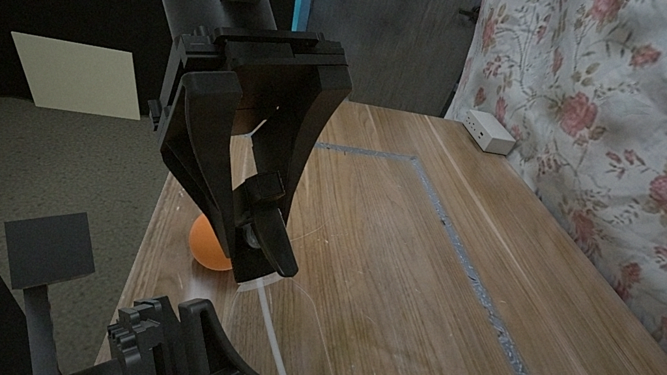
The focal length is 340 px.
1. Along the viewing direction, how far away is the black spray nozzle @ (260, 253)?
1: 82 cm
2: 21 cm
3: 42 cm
2
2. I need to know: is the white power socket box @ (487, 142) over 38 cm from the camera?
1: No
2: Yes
2
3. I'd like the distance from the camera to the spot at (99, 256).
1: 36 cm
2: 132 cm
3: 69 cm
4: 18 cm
2
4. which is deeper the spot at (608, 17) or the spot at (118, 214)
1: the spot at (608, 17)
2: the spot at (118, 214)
2
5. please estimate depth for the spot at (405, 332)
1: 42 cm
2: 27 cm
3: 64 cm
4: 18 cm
1
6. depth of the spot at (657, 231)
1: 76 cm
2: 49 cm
2
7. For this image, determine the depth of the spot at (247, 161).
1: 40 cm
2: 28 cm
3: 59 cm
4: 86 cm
3
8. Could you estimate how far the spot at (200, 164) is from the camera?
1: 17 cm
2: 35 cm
1
